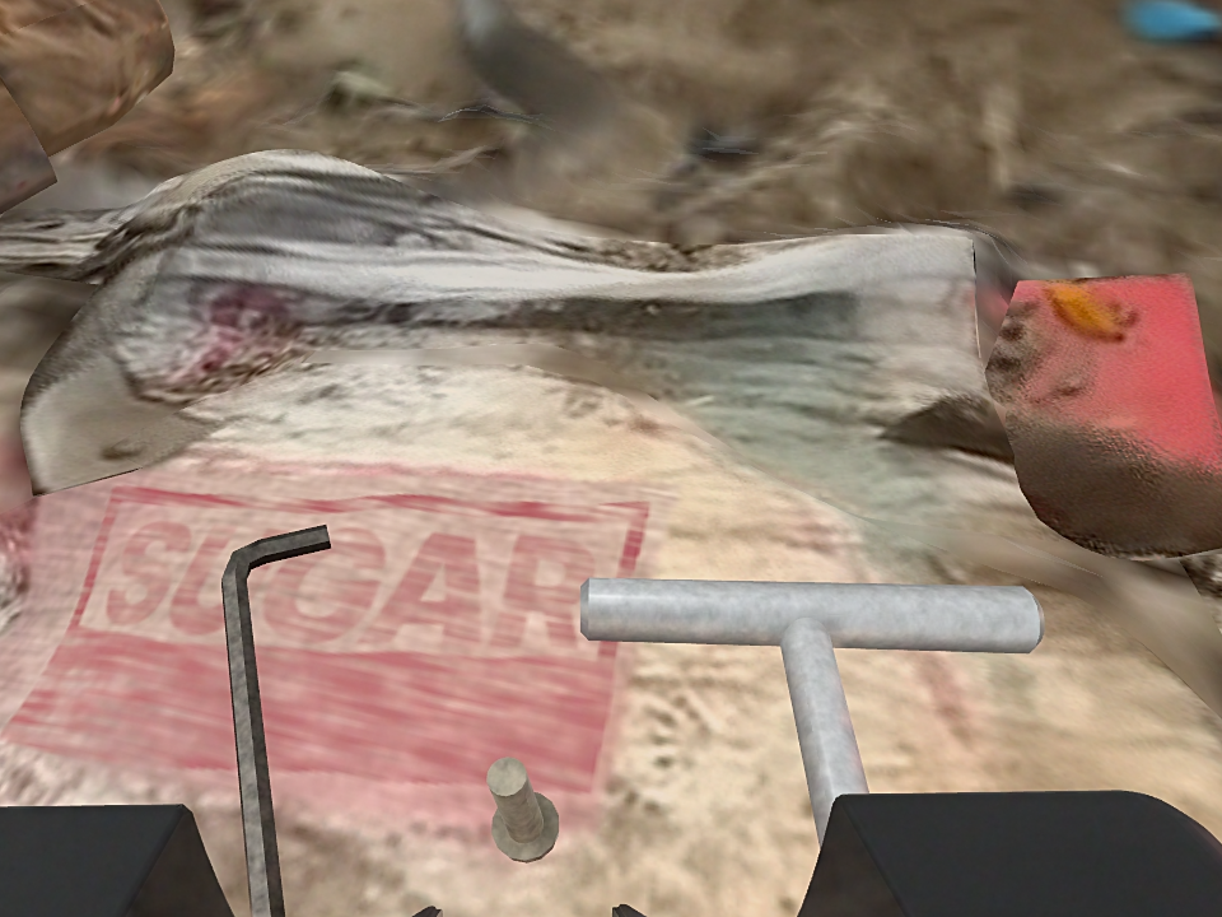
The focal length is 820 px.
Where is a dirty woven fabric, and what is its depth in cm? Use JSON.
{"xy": [311, 243], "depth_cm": 32.5}
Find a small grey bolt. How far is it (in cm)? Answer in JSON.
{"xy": [531, 817], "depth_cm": 15.7}
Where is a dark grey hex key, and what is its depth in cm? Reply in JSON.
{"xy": [238, 623], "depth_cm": 19.4}
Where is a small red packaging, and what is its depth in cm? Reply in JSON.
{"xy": [1060, 353], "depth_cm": 29.5}
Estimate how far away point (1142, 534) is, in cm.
23.4
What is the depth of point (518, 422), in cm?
26.3
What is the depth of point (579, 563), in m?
0.21
